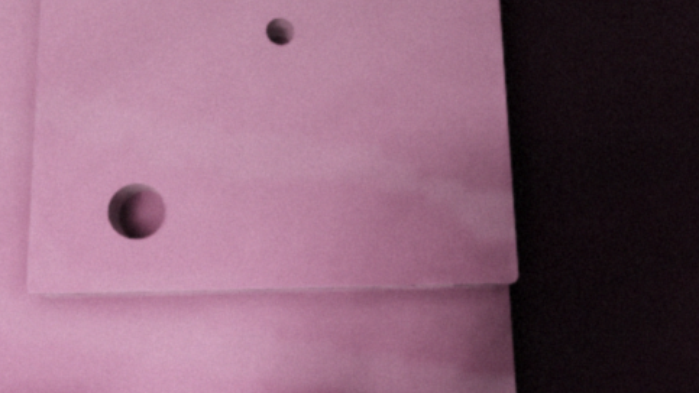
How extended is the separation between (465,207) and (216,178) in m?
0.079

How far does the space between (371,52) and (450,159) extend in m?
0.044

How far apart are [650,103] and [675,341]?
0.291 ft

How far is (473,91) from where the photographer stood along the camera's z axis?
0.192 metres

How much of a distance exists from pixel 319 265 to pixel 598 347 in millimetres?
107

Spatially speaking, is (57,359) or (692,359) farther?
(692,359)

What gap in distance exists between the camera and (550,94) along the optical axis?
0.717 feet

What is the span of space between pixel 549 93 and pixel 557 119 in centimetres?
1.0

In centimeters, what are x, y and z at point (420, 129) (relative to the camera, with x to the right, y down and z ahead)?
(2.3, -2.2, 18.8)

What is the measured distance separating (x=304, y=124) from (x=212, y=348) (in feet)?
0.253

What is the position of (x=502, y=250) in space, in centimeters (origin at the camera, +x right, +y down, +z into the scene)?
(4.9, 1.7, 18.5)

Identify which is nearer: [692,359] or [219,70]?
[219,70]

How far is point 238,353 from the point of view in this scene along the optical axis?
0.181 meters

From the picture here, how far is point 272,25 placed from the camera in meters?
0.190

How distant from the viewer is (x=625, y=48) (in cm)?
22.6

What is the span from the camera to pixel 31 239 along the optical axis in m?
0.165

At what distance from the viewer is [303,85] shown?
0.184m

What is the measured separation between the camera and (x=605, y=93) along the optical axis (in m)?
0.222

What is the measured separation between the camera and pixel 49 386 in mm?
172

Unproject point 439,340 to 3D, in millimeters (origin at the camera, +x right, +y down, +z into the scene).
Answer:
(30, 48, 192)
